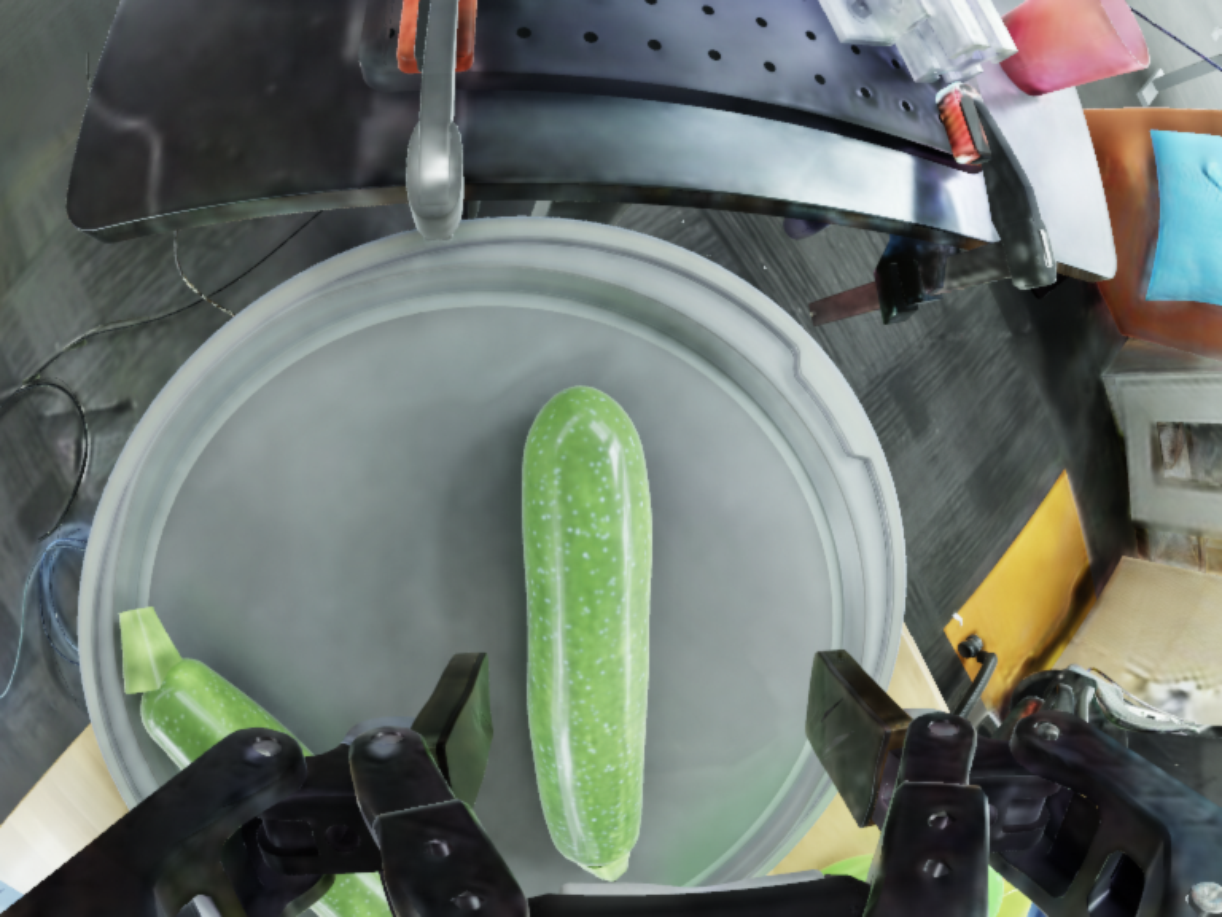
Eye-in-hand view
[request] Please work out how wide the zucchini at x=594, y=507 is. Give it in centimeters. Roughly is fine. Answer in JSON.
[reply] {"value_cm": 4}
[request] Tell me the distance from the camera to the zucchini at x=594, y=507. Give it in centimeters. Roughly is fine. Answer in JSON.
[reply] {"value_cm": 17}
